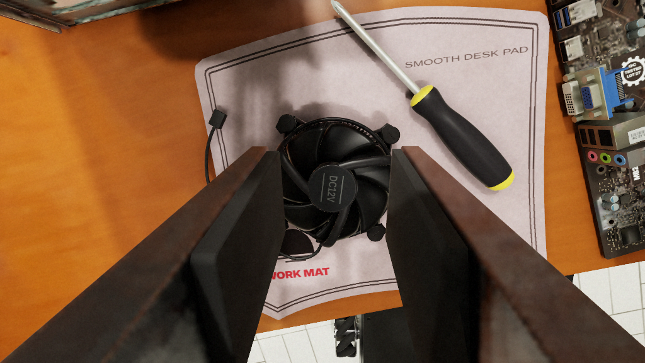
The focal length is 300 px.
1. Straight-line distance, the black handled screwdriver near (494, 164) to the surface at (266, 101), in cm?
18 centimetres
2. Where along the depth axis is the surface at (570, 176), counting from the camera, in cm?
24 centimetres
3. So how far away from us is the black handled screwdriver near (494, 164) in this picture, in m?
0.21 metres
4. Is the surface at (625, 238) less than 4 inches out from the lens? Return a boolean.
false
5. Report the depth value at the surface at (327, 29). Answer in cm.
22 centimetres
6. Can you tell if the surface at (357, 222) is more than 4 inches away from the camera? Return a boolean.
true
